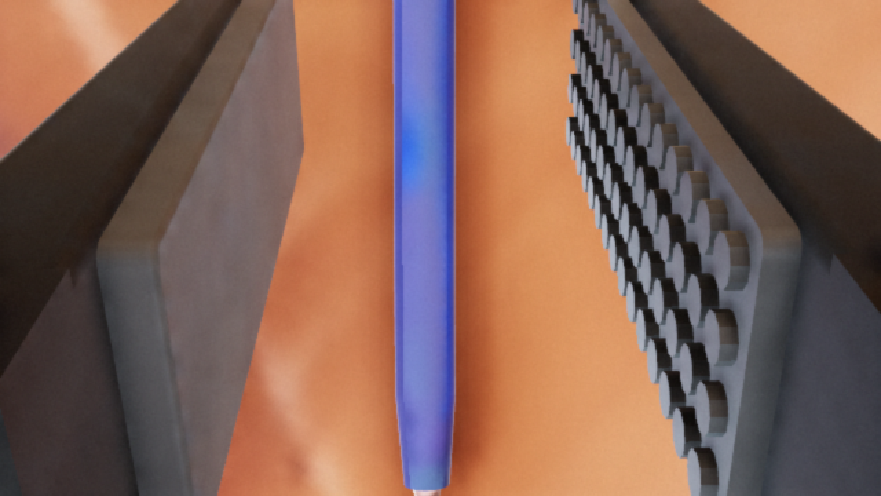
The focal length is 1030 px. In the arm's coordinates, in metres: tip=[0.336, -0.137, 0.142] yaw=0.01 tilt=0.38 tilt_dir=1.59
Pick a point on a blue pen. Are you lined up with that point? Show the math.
Blue pen: pixel (428, 212)
Spot straight below the gripper: (431, 86)
Gap right in the image ≈ 0.000 m
Gap up in the image ≈ -0.019 m
Image right, in the arm's axes = (cos(yaw), sin(yaw)) = (cos(0.01), sin(0.01)) = (1.000, 0.010)
Image up, in the arm's axes = (-sin(yaw), cos(yaw)) = (-0.010, 1.000)
Move = gap right × image right + gap up × image up = 0.000 × (1.000, 0.010) + (-0.019) × (-0.010, 1.000) = (0.000, -0.019) m
New position = tip + move = (0.336, -0.137) + (0.000, -0.019) = (0.336, -0.156) m
Distance to move = √(0.000² + (-0.019)²) = 0.019 m
Lined up (within 0.02 m)? 0.019 < 0.02, so yes
